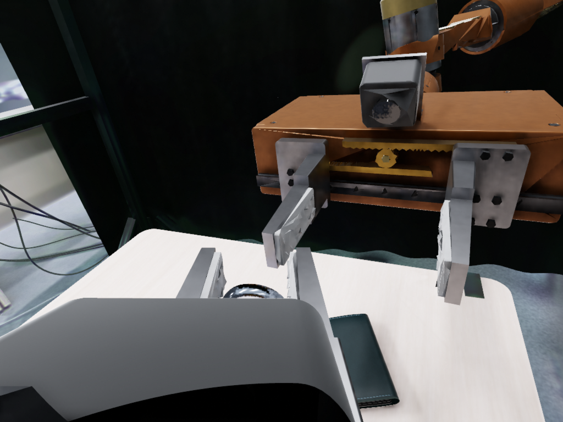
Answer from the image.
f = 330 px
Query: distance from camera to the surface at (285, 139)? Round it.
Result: 7 inches, roughly.
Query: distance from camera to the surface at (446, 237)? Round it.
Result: 4 inches, roughly.
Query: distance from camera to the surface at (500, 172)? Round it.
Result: 5 inches, roughly.
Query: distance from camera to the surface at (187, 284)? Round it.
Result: 3 inches, roughly.
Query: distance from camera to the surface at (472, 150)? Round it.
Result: 5 inches, roughly.
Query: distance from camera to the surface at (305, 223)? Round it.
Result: 6 inches, roughly.
